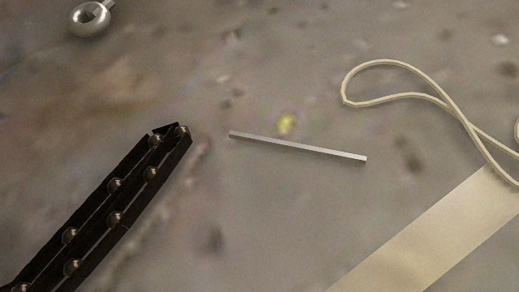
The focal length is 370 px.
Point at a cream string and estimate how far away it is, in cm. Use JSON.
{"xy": [458, 114], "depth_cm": 12.2}
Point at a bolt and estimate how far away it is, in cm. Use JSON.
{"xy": [96, 15], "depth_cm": 16.3}
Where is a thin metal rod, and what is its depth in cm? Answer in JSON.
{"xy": [305, 148], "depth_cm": 12.4}
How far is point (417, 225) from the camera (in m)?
0.110
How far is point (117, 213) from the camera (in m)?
0.117
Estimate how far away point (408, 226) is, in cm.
11.1
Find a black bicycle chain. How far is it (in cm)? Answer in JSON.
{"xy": [96, 225], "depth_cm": 11.5}
